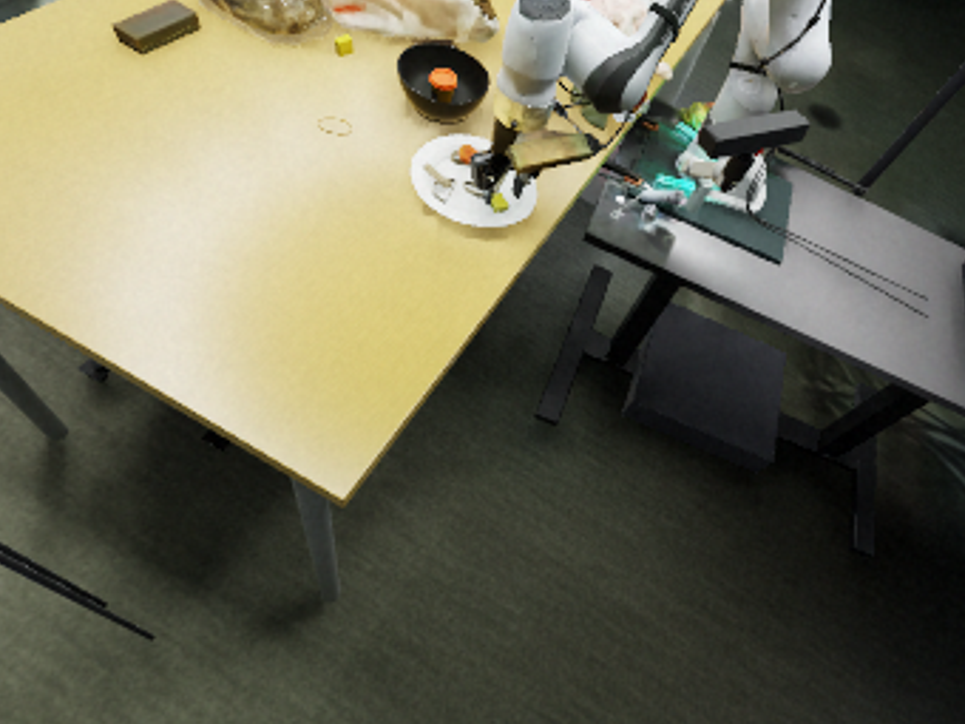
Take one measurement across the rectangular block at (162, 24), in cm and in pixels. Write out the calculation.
True span ≈ 13.5 cm
Edges: (120, 42), (194, 11)
Span in pixels = sqrt((194 - 120)^2 + (42 - 11)^2) = 80 px
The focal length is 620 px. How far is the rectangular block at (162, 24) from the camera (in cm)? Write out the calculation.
Distance from the camera = focal length * true span / span in pixels = 620 * 13.5 / 80 = 104.6 cm
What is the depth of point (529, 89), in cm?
87.0
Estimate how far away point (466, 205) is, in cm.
108.8
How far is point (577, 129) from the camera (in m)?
1.269
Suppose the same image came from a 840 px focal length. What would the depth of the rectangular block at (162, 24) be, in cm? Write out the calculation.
Distance from the camera = focal length * true span / span in pixels = 840 * 13.5 / 80 = 141.8 cm
